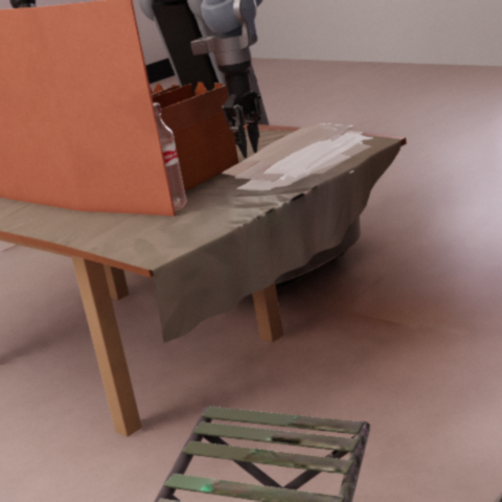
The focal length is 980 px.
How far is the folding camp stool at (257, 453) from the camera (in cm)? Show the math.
True span ≈ 30.4 cm
Endpoints: (178, 453), (363, 453)
Apparent span = 363 − 178 = 185 px
Depth = focal length × true span / apparent span = 980 × 30.4 / 185 = 161.0 cm
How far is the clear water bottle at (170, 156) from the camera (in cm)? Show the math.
True span ≈ 17.7 cm
Endpoints: (163, 122), (181, 207)
Apparent span = √((181 − 163)² + (207 − 122)²) = 87 px
Depth = focal length × true span / apparent span = 980 × 17.7 / 87 = 199.4 cm
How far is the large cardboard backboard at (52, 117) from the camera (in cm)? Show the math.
True span ≈ 44.2 cm
Endpoints: (44, 6), (59, 207)
Apparent span = √((59 − 44)² + (207 − 6)²) = 202 px
Depth = focal length × true span / apparent span = 980 × 44.2 / 202 = 214.4 cm
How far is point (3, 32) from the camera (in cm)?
202.8
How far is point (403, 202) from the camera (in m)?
3.324
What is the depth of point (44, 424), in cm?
229.3
